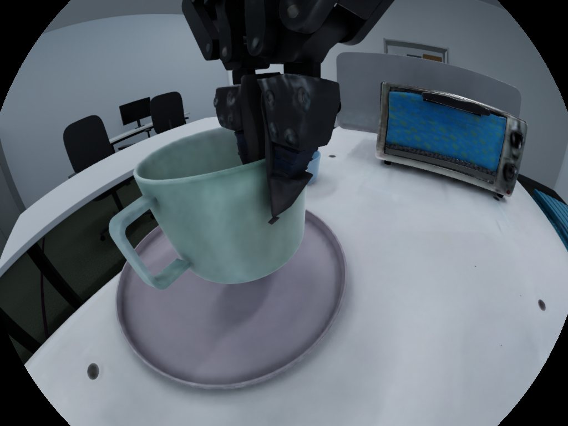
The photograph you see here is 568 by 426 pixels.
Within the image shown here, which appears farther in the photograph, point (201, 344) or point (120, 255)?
point (120, 255)

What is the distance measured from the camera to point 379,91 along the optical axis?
61.7 cm

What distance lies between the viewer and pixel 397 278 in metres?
0.191

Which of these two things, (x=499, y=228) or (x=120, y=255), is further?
(x=120, y=255)

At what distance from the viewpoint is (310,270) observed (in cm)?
21.2

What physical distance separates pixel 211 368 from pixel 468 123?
55.8 cm

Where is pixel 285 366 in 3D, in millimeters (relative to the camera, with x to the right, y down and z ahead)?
(1, 108, 118)

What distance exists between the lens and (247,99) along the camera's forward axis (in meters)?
0.075

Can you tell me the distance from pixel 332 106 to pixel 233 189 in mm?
54

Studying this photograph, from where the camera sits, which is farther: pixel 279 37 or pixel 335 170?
pixel 335 170

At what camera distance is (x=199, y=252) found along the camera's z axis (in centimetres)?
11.2

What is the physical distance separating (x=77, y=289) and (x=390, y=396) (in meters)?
1.919

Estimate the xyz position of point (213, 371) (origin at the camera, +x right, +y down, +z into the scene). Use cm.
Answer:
(-5.6, 12.6, 12.5)

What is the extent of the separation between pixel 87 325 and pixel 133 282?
90mm

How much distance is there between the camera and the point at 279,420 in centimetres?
9.4

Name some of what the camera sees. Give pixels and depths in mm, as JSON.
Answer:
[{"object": "green cup", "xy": [217, 224], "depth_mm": 99}, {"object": "toaster oven", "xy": [430, 133], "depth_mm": 341}]

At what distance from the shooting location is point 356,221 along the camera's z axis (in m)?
0.277

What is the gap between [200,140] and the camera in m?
0.179
